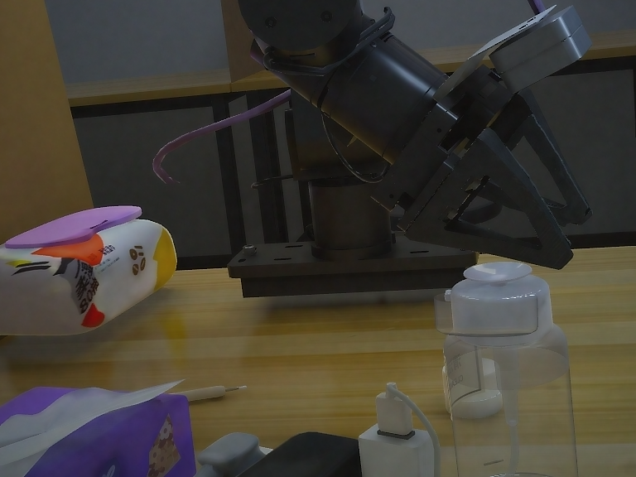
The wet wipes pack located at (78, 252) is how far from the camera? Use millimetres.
about 840 millimetres
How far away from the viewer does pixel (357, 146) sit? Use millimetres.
about 812 millimetres
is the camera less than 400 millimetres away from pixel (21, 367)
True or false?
false
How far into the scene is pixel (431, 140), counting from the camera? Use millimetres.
about 546 millimetres
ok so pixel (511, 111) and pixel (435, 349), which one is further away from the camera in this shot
pixel (435, 349)
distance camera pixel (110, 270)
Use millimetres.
about 856 millimetres
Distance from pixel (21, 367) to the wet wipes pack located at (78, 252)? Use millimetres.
about 96 millimetres
